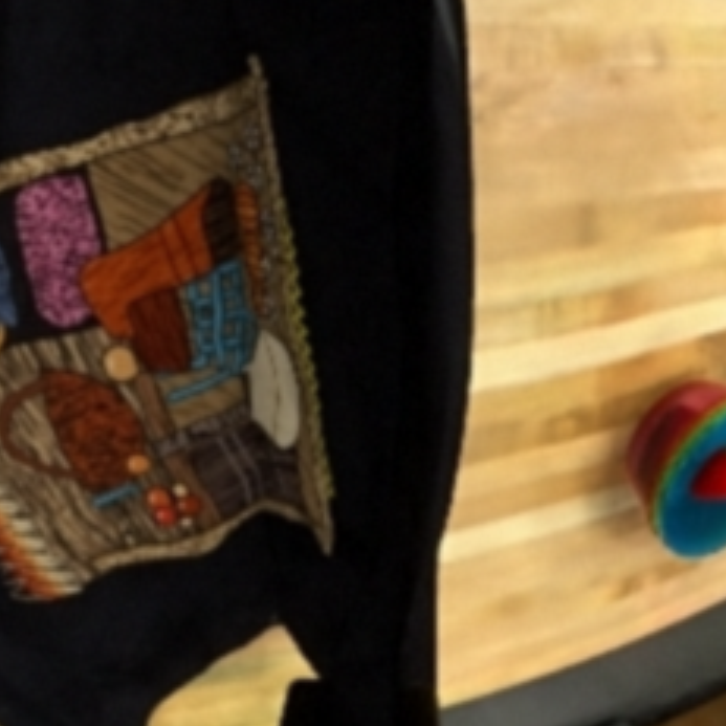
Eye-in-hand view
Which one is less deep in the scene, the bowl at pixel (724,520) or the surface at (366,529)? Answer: The surface at (366,529)
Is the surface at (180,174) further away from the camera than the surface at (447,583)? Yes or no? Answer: No
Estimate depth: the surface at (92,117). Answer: Approx. 29.3 cm
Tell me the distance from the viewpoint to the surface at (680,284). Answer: Approx. 42.1 cm
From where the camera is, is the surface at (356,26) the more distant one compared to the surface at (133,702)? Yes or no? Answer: No
